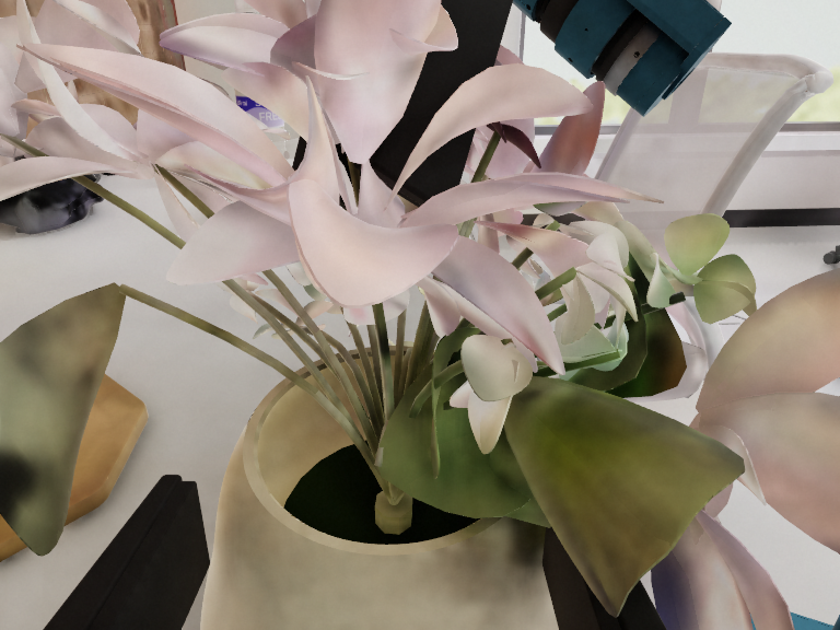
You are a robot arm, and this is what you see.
the point at column 333, row 411 alignment move from the gripper axis (m)	left by 0.010 / up by 0.016
L/R of the point at column 591, row 62 w.r.t. gripper	right
the point at column 185, row 155 L-R distance from jaws (m)	left by 0.044
distance from camera to the point at column 591, row 62 (m)	0.442
